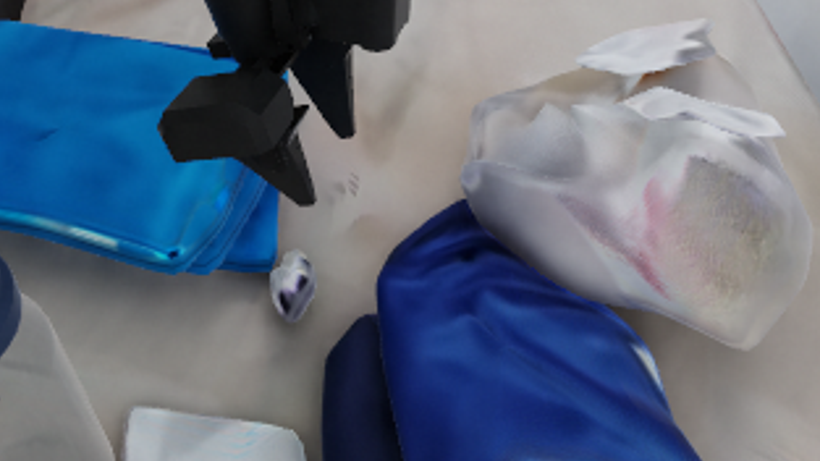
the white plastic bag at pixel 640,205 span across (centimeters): 17
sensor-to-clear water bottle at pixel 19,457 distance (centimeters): 41
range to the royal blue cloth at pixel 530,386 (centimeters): 49
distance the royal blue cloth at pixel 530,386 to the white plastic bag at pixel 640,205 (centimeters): 13
